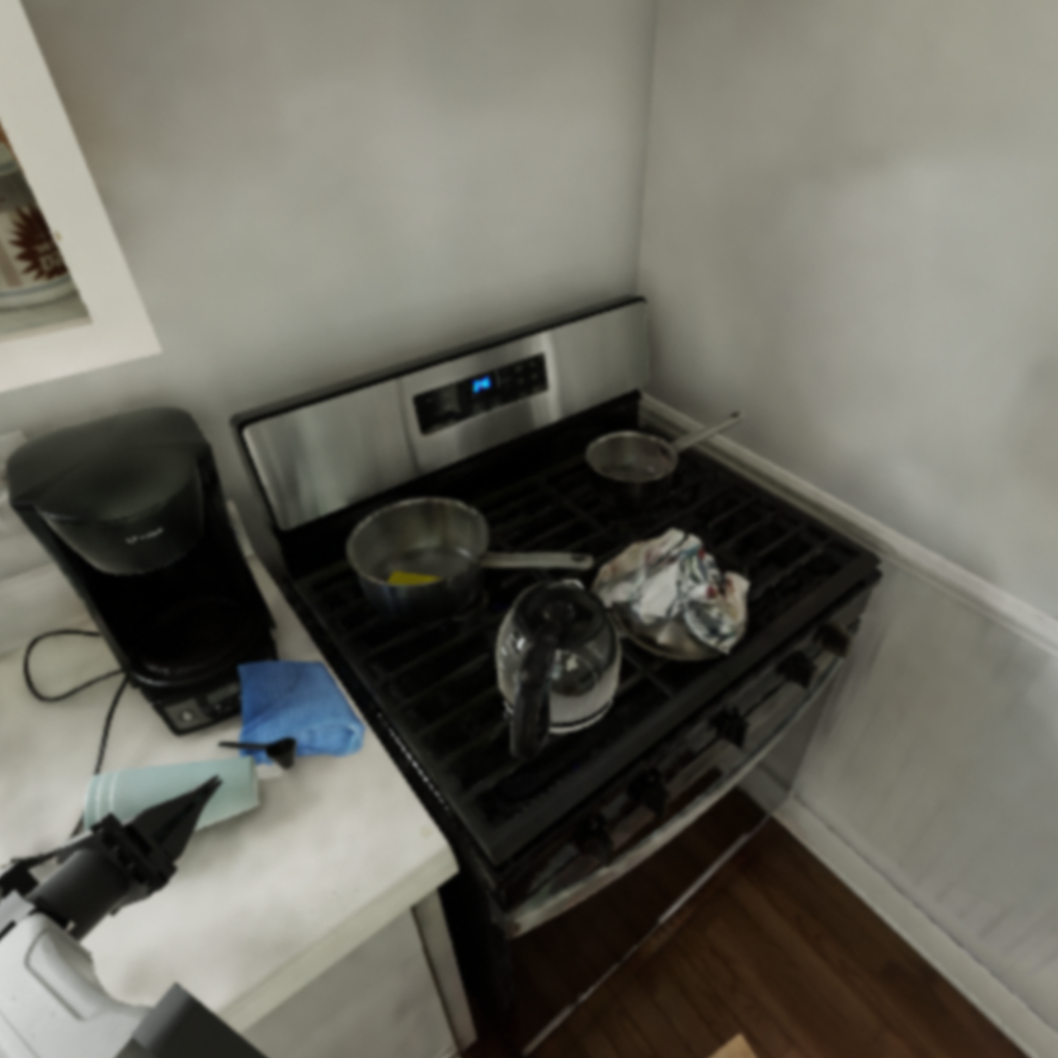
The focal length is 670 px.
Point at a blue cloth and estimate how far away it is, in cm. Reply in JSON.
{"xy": [334, 730], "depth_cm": 84.5}
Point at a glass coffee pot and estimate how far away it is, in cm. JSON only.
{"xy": [548, 645], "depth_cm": 72.8}
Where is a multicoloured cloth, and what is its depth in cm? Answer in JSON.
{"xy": [669, 583], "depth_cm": 89.4}
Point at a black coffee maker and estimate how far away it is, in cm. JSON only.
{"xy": [197, 596], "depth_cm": 95.3}
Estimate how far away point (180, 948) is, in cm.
65.5
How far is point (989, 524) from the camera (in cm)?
100.1
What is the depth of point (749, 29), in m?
0.993
